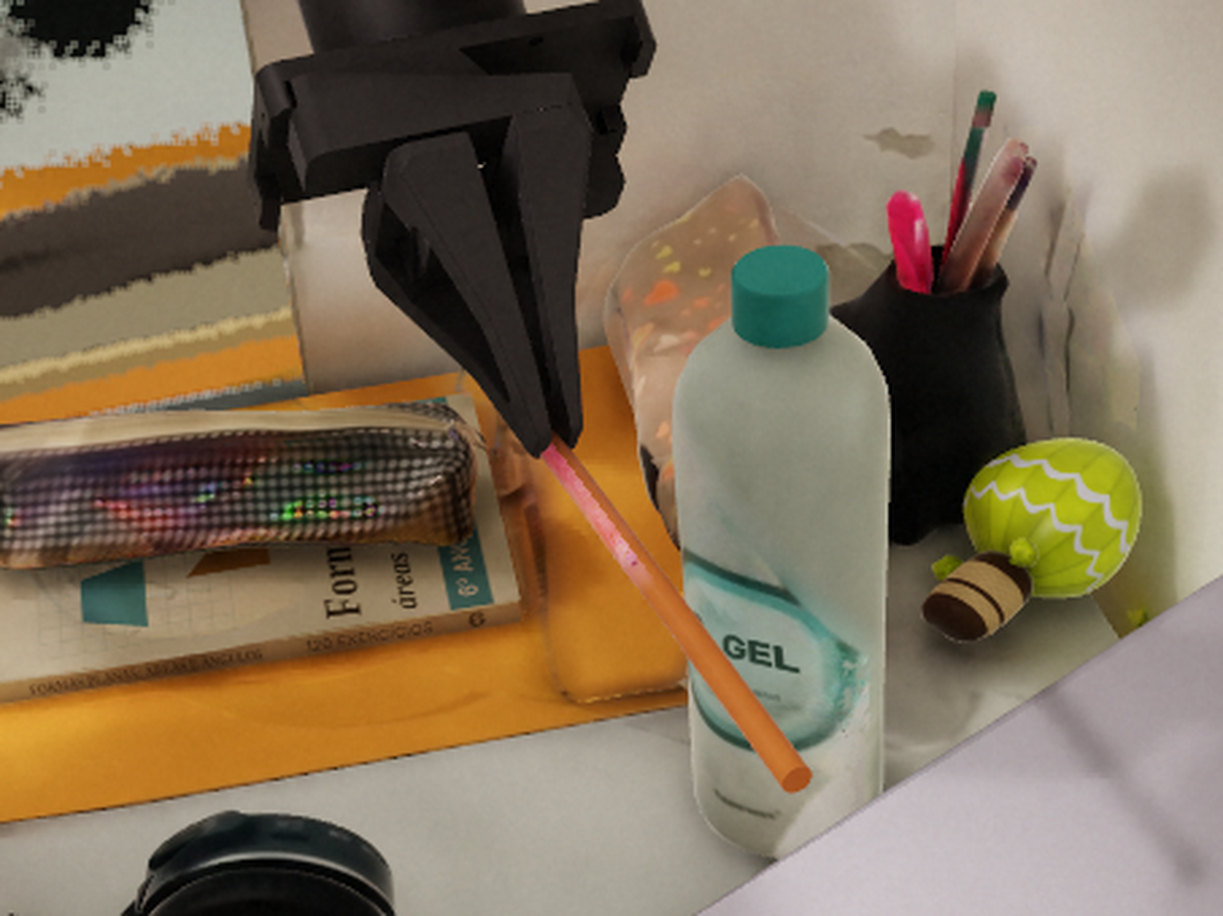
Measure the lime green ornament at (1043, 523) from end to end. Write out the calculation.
Actual span ≈ 8.1 cm
Endpoints: (934, 571), (1138, 483)
Span in the image = √((1138 - 934)² + (571 - 483)²) = 222 px
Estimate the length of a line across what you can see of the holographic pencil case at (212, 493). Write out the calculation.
Actual span ≈ 5.3 cm
Endpoints: (208, 410), (216, 551)
Span in the image = √((216 - 208)² + (551 - 410)²) = 141 px
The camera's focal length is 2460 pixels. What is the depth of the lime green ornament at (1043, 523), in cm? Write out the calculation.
Distance from the camera = focal length · actual span / span in the image = 2460 · 8.1 / 222 = 89.8 cm
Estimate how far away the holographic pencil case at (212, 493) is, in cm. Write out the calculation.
Distance from the camera = focal length · actual span / span in the image = 2460 · 5.3 / 141 = 92.5 cm
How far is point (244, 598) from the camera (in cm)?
92.8
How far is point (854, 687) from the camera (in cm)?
78.6
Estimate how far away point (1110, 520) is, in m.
0.893
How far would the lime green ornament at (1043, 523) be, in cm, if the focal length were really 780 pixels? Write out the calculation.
Distance from the camera = focal length · actual span / span in the image = 780 · 8.1 / 222 = 28.5 cm
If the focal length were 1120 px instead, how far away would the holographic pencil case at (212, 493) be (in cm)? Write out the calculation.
Distance from the camera = focal length · actual span / span in the image = 1120 · 5.3 / 141 = 42.1 cm
